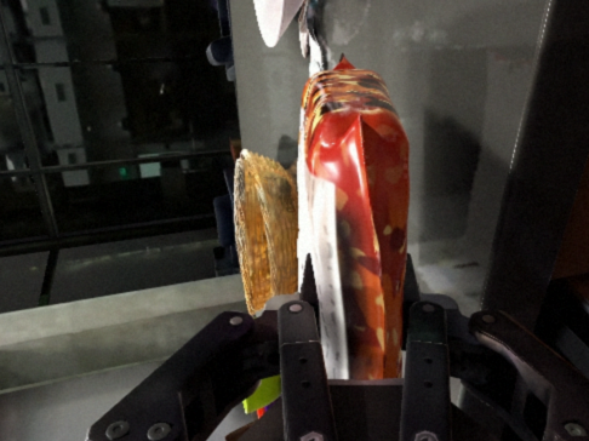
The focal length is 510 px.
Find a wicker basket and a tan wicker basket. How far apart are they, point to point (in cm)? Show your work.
Wicker basket: pixel (253, 273), depth ≈ 60.9 cm
Tan wicker basket: pixel (287, 273), depth ≈ 63.5 cm
Difference in the image plane ≈ 3.8 cm
Depth difference = 63.5 - 60.9 = 2.6 cm
Distance = √(difference in the image plane² + depth difference²) = √(3.8² + 2.6²) = 4.6 cm
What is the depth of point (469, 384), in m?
0.16
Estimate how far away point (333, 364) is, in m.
0.18
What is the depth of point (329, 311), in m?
0.17
